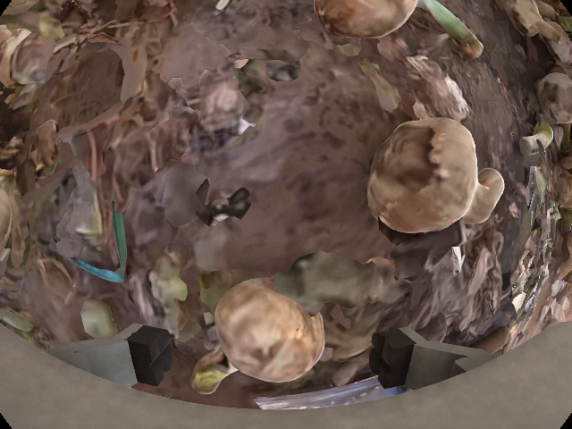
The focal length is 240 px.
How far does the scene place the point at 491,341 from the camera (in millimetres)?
130

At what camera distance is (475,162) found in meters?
0.072

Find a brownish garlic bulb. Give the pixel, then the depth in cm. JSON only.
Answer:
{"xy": [264, 319], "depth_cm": 8.2}

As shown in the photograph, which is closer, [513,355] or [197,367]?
[513,355]

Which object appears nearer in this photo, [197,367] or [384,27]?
[384,27]

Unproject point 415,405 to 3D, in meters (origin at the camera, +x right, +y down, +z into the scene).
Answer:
(0.022, 0.032, 0.027)

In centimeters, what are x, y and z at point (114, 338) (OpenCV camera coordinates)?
(-5.7, 4.1, 5.8)

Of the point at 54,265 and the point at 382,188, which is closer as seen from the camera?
the point at 382,188

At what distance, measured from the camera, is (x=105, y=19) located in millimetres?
86

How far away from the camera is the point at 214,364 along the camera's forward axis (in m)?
0.100

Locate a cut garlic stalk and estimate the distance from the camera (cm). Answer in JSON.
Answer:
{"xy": [530, 148], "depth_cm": 10.5}

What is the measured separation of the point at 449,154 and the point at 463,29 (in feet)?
0.349

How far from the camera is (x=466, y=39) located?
0.298 feet

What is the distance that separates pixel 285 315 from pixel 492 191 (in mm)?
117

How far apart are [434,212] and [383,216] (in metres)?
0.021

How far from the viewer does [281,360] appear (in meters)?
0.078

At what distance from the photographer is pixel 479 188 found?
85mm

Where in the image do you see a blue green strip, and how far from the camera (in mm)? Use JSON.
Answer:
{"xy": [120, 231], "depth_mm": 110}

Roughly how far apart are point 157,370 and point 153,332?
0.045ft

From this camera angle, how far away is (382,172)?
0.282ft
